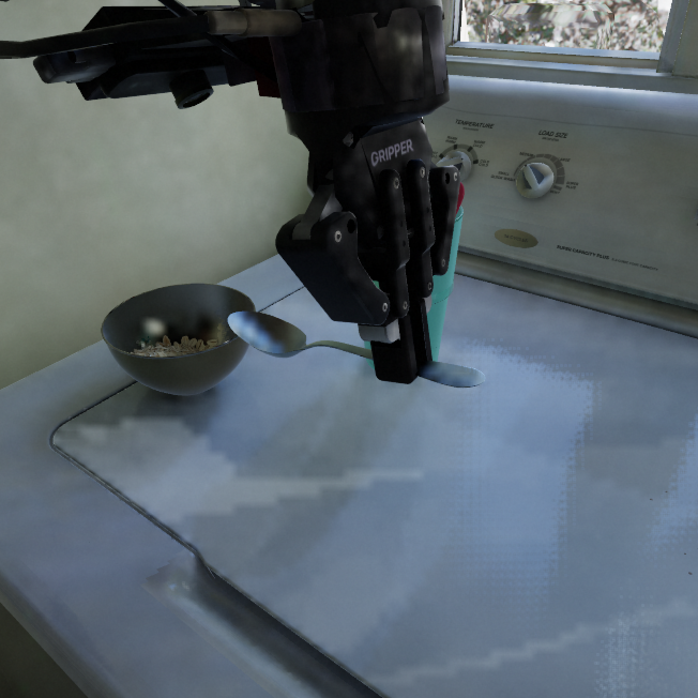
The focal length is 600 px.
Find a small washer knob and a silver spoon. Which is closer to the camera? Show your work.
Small washer knob: at (536, 177), depth: about 63.1 cm
Silver spoon: at (279, 339), depth: about 37.7 cm
Comparison: 37.7 < 63.1
Answer: silver spoon
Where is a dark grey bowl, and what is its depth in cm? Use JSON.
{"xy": [162, 317], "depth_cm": 53.6}
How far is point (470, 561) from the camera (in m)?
0.355
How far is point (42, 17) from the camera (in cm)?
50.3
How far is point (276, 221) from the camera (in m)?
0.810
